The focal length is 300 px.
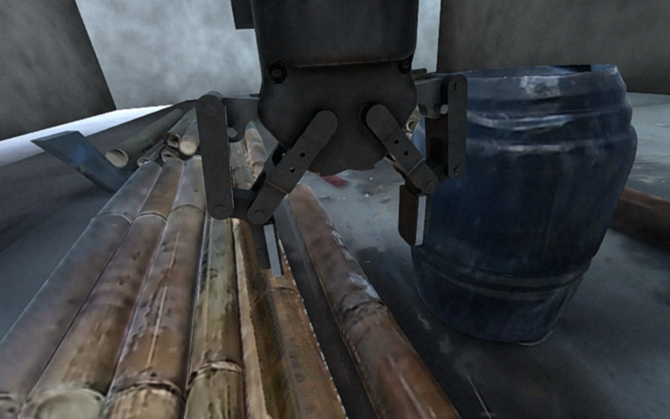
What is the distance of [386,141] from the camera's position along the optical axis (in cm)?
15.4

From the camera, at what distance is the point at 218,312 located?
0.429m

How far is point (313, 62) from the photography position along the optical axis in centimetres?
11.8

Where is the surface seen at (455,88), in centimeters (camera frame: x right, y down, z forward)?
(6.3, -6.3, 15.6)

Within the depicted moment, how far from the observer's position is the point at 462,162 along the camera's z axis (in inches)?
7.04

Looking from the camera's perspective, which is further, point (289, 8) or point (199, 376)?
point (199, 376)

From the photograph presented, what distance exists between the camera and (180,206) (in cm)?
71.9

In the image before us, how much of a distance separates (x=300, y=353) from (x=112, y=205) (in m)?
0.711

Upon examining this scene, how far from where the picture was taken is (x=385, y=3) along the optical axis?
0.110 metres

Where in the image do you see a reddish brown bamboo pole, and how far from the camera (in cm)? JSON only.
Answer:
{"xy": [358, 315], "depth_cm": 39.4}

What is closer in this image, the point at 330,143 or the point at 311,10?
the point at 311,10

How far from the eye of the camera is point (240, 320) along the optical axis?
0.442 meters

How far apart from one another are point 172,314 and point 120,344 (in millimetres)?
89

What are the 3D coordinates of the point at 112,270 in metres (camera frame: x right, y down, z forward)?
(-0.392, 0.107, 0.527)

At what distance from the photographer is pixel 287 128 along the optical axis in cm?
14.3

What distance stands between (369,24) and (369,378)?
13.44 inches

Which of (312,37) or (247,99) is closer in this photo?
(312,37)

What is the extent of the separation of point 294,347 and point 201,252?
1.275ft
